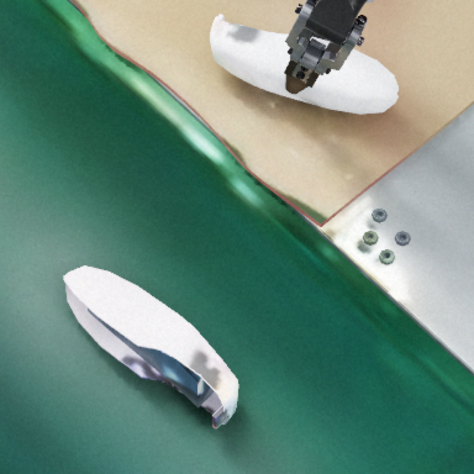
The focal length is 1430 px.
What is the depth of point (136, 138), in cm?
94.8
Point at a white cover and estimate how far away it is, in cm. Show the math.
Position in the image: (135, 336)
Endpoints: (130, 370), (173, 311)
Size in pixels = sqrt((173 - 130)**2 + (370 - 311)**2) = 73 px
Actual size ~ 4.6 cm
Depth = focal length * actual size / size in pixels = 1430 * 4.6 / 73 = 90.1 cm
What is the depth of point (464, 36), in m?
0.98
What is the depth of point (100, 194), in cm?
92.4
